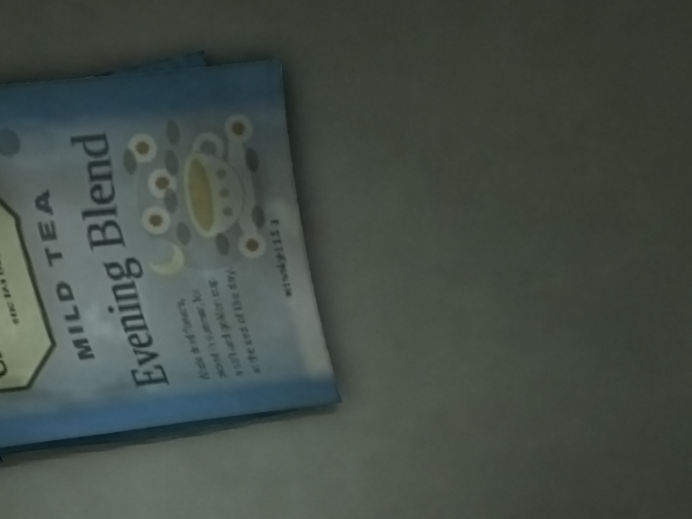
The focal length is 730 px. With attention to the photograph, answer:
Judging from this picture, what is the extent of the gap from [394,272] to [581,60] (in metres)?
0.05

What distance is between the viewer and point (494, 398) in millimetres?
142

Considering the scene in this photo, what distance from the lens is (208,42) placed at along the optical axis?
0.12 meters

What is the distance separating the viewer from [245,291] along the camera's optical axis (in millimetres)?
130

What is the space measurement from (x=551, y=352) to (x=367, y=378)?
3.5cm

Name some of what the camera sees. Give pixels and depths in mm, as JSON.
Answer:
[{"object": "light blue packet", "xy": [184, 181], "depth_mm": 123}]

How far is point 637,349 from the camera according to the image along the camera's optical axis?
0.14 m

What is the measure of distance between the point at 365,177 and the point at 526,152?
2.8 centimetres

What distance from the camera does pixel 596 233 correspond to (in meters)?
0.13

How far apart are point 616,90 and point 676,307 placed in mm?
42

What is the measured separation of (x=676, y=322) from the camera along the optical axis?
5.24 inches

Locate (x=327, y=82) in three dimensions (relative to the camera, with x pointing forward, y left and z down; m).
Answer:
(0.121, 0.003, -0.029)

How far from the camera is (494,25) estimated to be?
116mm

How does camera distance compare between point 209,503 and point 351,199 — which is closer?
point 351,199

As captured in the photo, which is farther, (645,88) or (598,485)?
(598,485)

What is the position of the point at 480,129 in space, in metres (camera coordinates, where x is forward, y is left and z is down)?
(0.122, -0.023, -0.022)

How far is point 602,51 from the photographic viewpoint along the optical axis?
116mm
